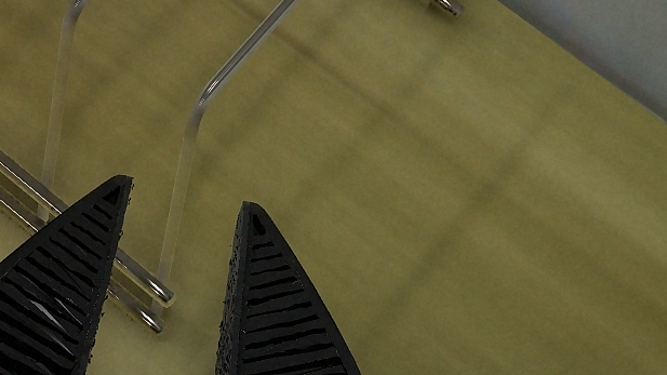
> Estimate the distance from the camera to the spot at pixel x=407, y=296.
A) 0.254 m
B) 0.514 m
B
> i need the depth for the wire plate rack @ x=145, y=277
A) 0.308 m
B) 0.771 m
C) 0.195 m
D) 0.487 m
D
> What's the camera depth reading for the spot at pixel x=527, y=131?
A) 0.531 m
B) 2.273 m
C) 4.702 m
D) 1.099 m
A
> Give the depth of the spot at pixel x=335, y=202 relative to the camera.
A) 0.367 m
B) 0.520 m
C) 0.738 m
B
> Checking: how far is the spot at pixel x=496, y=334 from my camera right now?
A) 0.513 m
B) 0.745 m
A
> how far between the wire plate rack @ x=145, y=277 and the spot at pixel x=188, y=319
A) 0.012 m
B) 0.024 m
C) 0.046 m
B
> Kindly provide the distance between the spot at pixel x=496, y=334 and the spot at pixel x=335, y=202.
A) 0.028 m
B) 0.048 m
B
